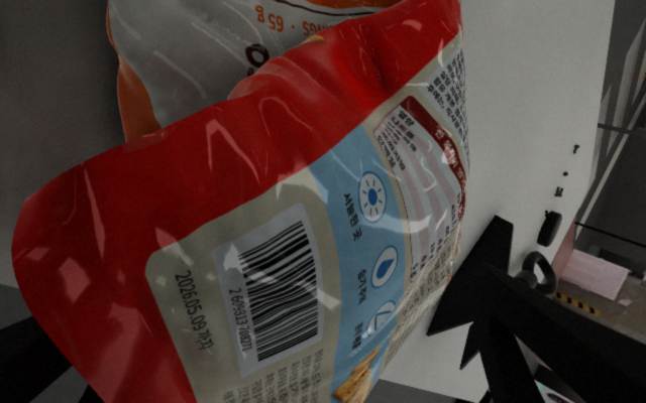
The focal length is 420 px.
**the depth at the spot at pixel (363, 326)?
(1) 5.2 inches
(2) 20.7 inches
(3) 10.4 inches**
1

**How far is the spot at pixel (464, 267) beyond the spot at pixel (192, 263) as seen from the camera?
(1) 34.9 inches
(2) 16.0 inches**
2

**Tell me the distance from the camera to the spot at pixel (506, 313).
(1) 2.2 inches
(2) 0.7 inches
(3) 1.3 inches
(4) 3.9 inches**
4

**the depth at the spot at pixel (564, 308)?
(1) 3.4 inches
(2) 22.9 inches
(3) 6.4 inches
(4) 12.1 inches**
1

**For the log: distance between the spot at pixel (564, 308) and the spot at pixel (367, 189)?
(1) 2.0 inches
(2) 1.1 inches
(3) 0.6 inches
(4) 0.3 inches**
1

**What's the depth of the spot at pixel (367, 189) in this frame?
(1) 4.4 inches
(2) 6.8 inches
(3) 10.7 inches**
1

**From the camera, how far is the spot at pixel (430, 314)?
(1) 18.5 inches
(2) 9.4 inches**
1

